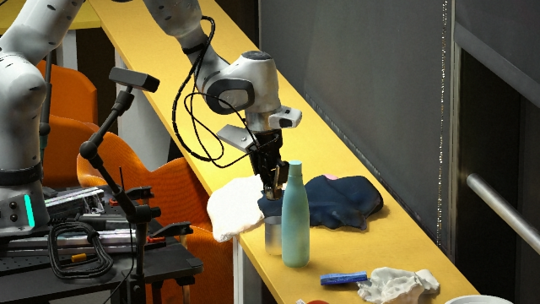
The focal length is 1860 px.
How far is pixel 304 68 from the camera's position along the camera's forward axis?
600.5 cm

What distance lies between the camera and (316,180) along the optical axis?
486.7 cm

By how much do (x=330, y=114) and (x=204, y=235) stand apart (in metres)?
0.952

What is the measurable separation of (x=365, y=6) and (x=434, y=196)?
0.705 m

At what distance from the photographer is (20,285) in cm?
402.9

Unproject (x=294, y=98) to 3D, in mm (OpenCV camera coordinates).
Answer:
(75, -168, 5838)

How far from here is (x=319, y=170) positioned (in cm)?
520.0

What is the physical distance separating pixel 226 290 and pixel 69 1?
3.975 ft

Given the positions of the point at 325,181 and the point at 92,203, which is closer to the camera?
the point at 92,203

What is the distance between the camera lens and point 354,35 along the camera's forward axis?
5392 millimetres

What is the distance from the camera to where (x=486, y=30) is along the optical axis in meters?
4.298

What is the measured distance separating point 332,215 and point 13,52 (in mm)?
1046

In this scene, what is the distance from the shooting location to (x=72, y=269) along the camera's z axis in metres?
4.109

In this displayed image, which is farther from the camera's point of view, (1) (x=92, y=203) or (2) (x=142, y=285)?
(1) (x=92, y=203)

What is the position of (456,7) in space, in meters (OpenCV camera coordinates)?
(0.450, -0.348, 4.484)

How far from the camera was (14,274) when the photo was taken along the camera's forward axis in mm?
4088

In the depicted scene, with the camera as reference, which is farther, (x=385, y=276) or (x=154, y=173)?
(x=154, y=173)
